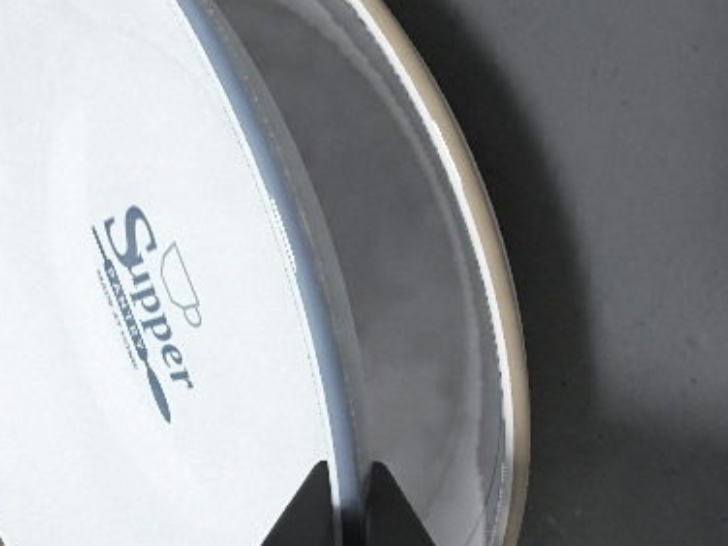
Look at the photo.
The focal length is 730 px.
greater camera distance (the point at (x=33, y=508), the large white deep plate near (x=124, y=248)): The point at (x=33, y=508)
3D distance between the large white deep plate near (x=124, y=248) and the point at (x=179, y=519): 0.08 meters
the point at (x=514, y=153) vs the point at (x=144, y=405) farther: The point at (x=144, y=405)
